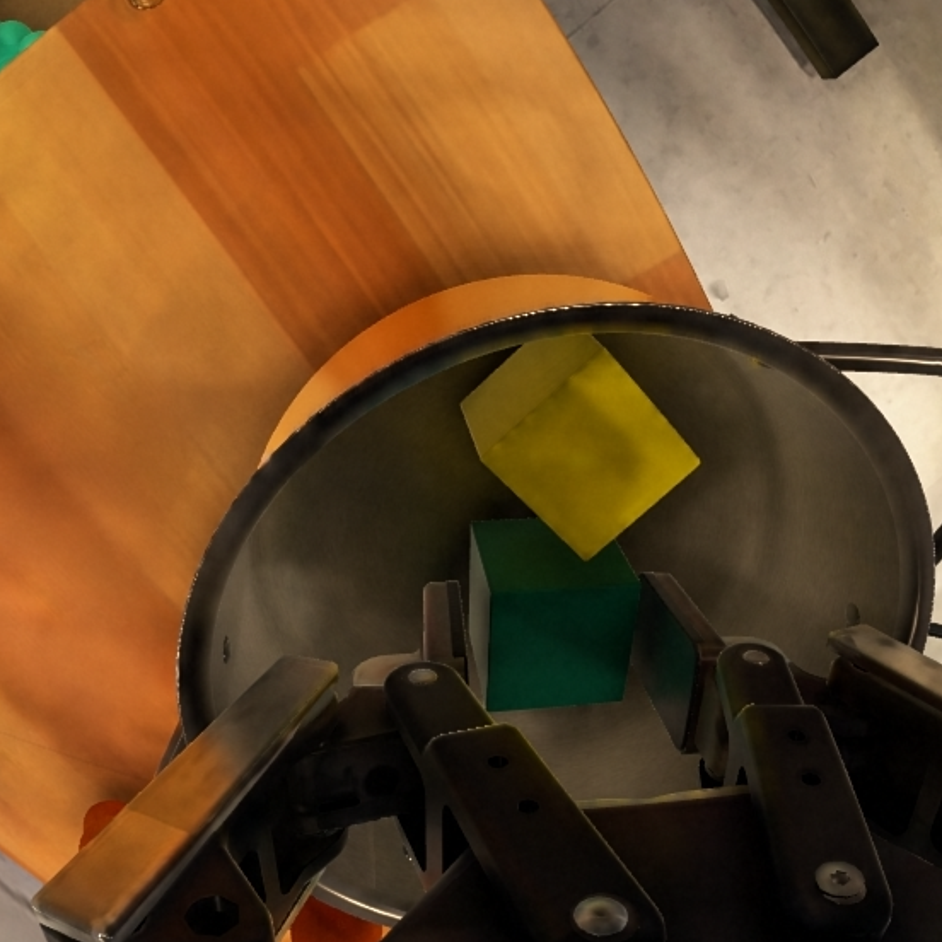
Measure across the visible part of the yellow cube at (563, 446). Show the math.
Real size ≈ 2.8 cm
Edge pixels: (512, 491), (635, 384)
Apparent size = √((635 - 512)² + (491 - 384)²) = 163 px
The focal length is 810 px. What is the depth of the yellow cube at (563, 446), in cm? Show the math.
Distance from the camera = focal length × real size / apparent size = 810 × 2.8 / 163 = 13.9 cm
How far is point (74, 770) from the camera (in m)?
0.207
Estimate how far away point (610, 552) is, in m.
0.161
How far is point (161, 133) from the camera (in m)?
0.132
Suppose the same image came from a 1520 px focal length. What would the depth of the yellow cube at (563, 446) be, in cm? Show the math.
Distance from the camera = focal length × real size / apparent size = 1520 × 2.8 / 163 = 26.1 cm
